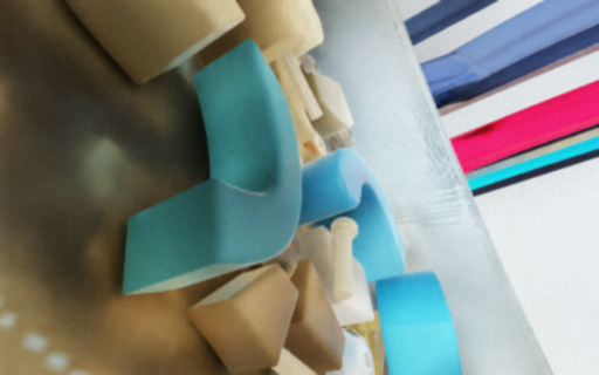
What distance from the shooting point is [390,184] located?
141 millimetres

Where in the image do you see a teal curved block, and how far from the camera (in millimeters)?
(261,143), 51 millimeters

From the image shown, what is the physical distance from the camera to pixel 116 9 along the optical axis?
42 millimetres

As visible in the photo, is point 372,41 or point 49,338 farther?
point 372,41

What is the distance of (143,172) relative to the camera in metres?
0.045

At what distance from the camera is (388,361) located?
0.078 meters

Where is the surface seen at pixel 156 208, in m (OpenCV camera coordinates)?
(-0.016, 0.002, 0.036)

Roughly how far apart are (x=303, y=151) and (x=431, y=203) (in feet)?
0.224

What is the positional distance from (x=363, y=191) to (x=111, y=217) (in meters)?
0.054

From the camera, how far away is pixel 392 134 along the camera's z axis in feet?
0.452

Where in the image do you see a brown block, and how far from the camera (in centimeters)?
(266, 292), 4.4 centimeters

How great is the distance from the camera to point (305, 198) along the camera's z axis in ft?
0.202

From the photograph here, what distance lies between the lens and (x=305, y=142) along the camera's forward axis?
87 mm

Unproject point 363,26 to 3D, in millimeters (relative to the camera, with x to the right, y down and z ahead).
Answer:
(23, -59, 121)

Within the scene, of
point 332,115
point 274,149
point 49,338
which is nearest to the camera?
point 49,338

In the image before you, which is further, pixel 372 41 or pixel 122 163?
pixel 372 41

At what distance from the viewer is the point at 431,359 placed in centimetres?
7.6

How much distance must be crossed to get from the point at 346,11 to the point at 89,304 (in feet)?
0.392

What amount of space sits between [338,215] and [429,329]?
0.034m
